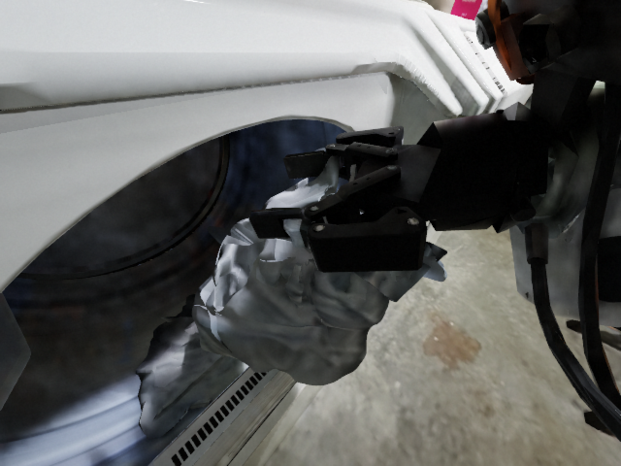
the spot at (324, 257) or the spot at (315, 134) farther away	the spot at (315, 134)
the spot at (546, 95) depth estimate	125 mm
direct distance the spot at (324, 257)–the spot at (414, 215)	51 mm
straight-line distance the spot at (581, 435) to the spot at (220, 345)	1224 mm
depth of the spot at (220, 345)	256 mm
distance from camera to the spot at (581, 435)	788 mm
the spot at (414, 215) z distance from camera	122 mm
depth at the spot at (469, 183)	130 mm
